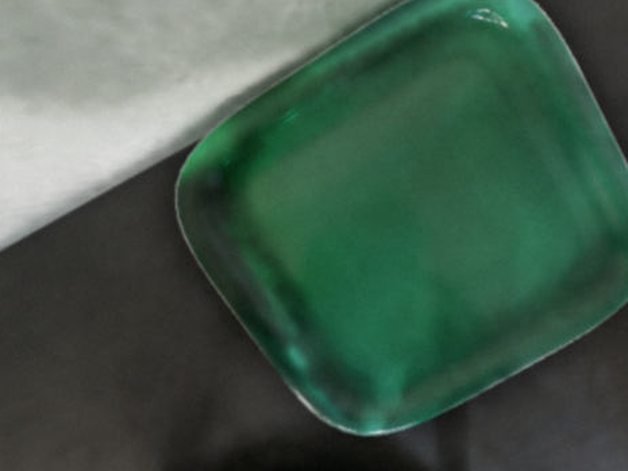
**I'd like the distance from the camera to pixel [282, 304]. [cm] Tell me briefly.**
The distance from the camera to pixel [282, 304] is 8.4 centimeters.

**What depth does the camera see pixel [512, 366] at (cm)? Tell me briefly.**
The distance from the camera to pixel [512, 366] is 7.9 centimeters.

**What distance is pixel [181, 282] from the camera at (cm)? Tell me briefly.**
The z-distance from the camera to pixel [181, 282] is 8.9 centimeters.

